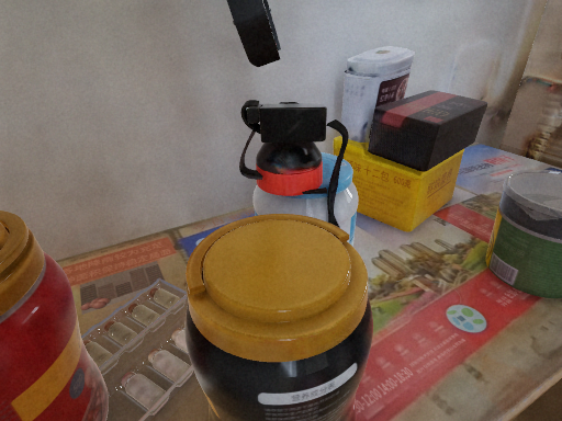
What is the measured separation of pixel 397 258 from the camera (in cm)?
55.0

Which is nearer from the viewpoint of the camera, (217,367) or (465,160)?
(217,367)

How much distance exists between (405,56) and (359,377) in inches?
21.88

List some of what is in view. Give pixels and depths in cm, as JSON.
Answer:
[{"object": "black headlamp", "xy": [285, 157], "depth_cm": 37.7}, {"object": "round tub", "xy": [524, 268], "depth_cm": 46.1}, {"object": "yellow box", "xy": [395, 192], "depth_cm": 59.5}, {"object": "black box", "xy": [427, 154], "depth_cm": 52.6}, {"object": "white vial", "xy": [170, 366], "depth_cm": 36.1}]

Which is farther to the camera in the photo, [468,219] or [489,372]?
[468,219]

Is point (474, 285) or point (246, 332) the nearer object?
point (246, 332)

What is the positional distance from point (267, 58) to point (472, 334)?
0.390 meters

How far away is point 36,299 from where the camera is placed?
220 mm

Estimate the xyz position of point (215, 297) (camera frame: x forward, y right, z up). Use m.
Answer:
(0.211, -0.040, -0.053)

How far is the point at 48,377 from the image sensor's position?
230 mm

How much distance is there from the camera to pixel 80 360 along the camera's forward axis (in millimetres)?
272

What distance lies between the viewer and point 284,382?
0.656 feet

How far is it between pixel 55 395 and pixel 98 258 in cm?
36.2

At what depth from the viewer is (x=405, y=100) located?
1.991 ft

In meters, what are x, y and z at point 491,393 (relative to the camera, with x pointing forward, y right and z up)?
(0.355, 0.214, -0.186)

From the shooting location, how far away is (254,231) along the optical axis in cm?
26.6

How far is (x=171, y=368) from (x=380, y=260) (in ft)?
1.110

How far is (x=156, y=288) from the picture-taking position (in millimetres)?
468
